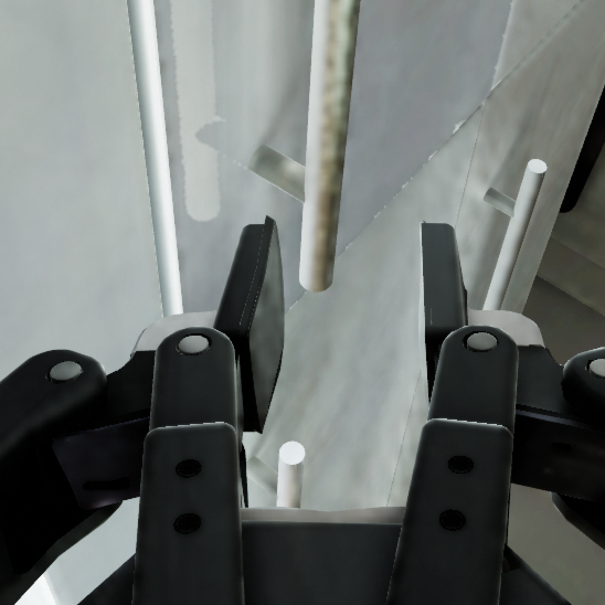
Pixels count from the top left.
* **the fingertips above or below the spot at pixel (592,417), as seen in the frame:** above
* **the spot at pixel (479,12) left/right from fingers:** right: 2 inches
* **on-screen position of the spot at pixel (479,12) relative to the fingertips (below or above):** above
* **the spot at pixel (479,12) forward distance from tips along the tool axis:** 10 inches
